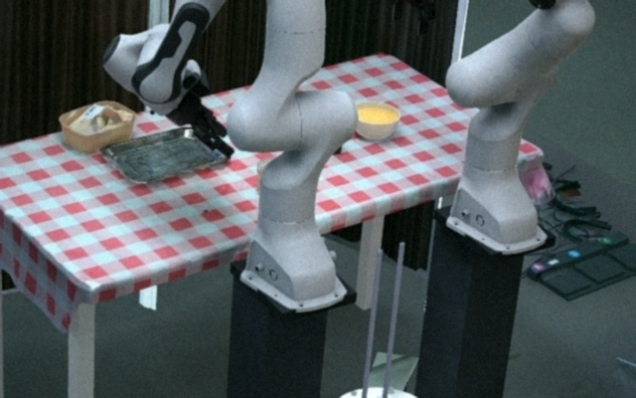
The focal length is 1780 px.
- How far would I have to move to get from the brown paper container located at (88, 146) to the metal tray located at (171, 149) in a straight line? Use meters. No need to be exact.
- From the brown paper container located at (88, 146) to the metal tray located at (171, 149) it is 0.2 metres.
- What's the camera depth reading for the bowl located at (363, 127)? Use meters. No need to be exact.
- The bowl located at (363, 127) is at a depth of 4.1 metres.
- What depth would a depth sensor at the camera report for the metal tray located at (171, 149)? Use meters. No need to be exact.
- Along the camera's viewing axis, the metal tray located at (171, 149) is 4.0 metres out.
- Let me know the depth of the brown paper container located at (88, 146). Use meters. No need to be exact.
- Measured from the camera, the brown paper container located at (88, 146) is 3.9 metres away.
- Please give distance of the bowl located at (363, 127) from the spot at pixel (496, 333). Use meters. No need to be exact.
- A string stretched from the bowl located at (363, 127) to the spot at pixel (496, 333) would measure 0.6 metres.
